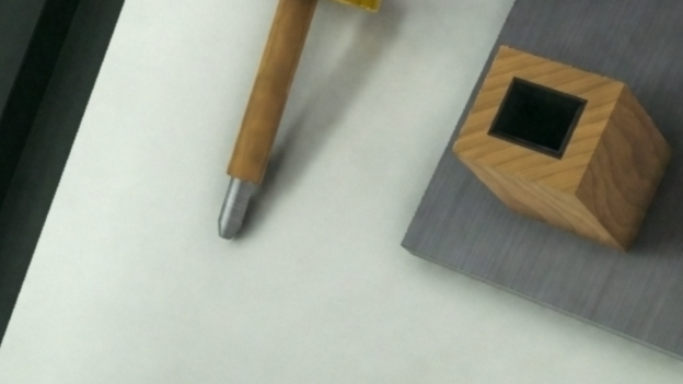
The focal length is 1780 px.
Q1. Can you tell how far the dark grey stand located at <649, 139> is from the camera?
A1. 39.0 centimetres

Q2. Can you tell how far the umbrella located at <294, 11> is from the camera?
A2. 44.4 centimetres

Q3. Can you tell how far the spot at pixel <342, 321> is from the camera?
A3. 43.5 centimetres

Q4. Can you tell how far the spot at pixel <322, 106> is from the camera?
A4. 45.8 centimetres

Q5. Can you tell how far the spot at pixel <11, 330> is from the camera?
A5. 47.4 centimetres

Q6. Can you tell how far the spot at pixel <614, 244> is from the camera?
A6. 39.7 centimetres

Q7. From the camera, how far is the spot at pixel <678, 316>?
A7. 39.2 centimetres

